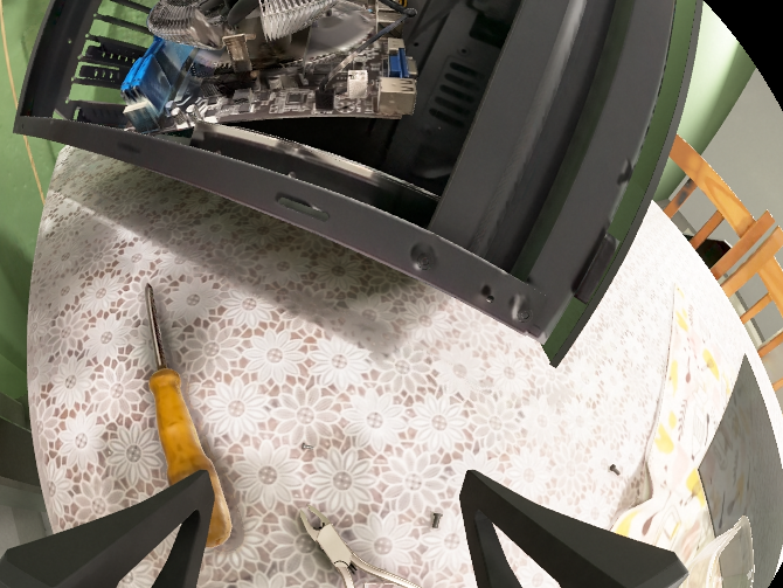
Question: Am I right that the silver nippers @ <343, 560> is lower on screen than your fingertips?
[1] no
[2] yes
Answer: 2

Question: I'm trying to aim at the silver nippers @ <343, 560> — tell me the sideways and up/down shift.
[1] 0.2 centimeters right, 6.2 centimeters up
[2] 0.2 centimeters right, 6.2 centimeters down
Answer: 2

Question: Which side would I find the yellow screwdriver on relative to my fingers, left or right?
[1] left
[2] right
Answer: 1

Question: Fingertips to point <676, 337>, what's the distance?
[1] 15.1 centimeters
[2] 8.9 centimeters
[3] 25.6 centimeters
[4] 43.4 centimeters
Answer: 4

